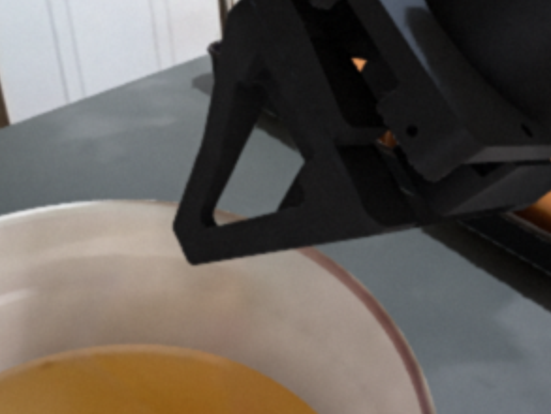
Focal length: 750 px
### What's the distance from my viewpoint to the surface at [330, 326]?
0.220 m

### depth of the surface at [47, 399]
0.248 m

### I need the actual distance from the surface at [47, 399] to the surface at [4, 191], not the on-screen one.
0.415 m

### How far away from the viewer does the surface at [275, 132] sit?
0.691 m

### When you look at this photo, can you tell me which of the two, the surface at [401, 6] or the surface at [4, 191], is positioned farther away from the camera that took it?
the surface at [4, 191]

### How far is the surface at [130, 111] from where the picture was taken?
0.748 m

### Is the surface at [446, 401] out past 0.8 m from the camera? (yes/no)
no

